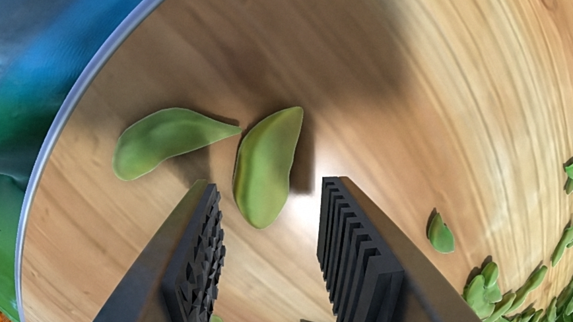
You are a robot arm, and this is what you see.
The gap from the gripper tips to the pod near (276, 134) is around 2.4 centimetres.
The horizontal and vertical correction to target pixel (522, 301) is 18.0 centimetres right and 8.5 centimetres down.
The forward distance from the fingertips along the gripper's axis to pixel (269, 208) is 1.3 centimetres.
The camera depth at pixel (522, 301) is 11.4 centimetres.
